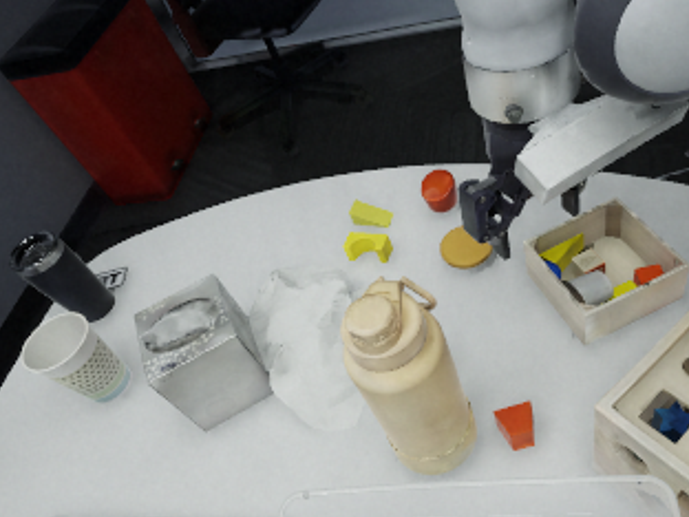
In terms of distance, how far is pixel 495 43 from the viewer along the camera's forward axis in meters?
0.397

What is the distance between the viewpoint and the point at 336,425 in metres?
0.672

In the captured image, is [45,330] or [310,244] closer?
[45,330]

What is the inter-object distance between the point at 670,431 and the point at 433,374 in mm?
247

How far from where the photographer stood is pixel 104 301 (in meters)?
0.913

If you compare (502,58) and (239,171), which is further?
(239,171)

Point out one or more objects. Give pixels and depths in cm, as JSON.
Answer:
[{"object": "tan water bottle", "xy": [425, 403], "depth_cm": 48.0}, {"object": "silver tissue box", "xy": [206, 350], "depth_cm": 63.9}, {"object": "red bin", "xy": [109, 111], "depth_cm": 206.8}, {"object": "small wooden box", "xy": [630, 241], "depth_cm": 68.8}]

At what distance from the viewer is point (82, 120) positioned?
6.863 feet

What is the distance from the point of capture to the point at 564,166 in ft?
1.292

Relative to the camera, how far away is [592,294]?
0.615 m

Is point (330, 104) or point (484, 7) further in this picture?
point (330, 104)

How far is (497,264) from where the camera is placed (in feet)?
2.465

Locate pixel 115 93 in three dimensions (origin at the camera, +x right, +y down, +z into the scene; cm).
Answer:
(-78.4, -56.9, 210.6)

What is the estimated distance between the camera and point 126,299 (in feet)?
3.074

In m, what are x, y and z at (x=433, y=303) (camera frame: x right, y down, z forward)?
(0.078, 0.039, 0.488)

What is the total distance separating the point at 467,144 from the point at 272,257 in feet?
4.270

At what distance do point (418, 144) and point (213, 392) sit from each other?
5.177 feet

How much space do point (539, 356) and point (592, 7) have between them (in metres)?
0.439
